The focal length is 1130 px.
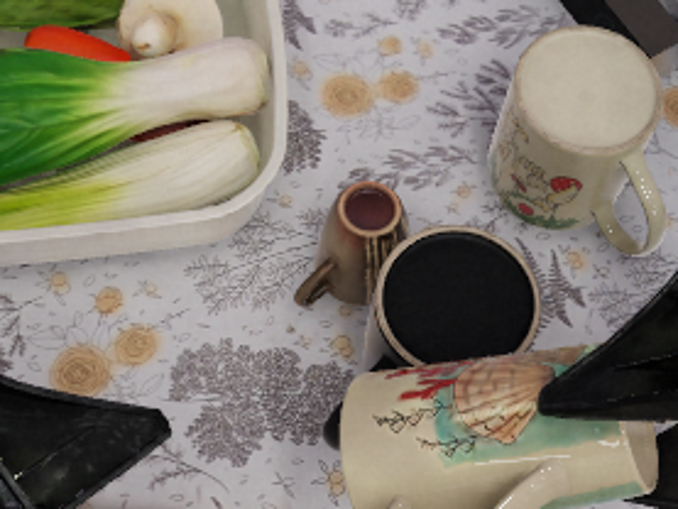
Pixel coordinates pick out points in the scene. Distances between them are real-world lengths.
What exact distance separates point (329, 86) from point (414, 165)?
9.3cm

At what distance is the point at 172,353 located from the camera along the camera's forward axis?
782mm

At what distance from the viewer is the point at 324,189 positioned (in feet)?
2.757

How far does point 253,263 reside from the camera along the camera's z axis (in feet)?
2.668

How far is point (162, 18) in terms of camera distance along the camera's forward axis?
809 millimetres

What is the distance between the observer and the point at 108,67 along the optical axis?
0.789 meters

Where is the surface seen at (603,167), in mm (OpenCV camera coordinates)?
(176, -57, 749)

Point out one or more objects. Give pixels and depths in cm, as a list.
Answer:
- beige patterned mug (461,427): 53.4 cm
- cream mug (578,143): 73.9 cm

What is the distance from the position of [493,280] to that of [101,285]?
0.282 meters

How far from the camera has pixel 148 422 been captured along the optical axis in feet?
1.666

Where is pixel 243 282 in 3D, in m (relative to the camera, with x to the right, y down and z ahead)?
(-0.067, 0.020, 0.806)

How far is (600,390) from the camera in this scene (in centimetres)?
50.6

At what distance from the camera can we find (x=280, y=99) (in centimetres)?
77.4
